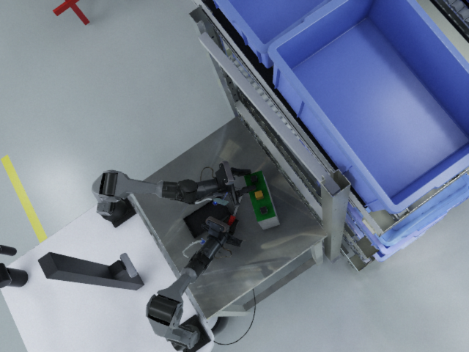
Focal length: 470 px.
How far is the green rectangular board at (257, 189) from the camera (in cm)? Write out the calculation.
Real span ≈ 17.3 cm
Endpoints: (252, 173), (266, 219)
Apparent span = √((266 - 252)² + (219 - 173)²) = 48 px
Depth = focal length · real span / apparent span = 470 · 17.3 / 48 = 169.4 cm
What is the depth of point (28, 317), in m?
1.89
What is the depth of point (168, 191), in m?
1.52
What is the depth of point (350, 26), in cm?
128.0
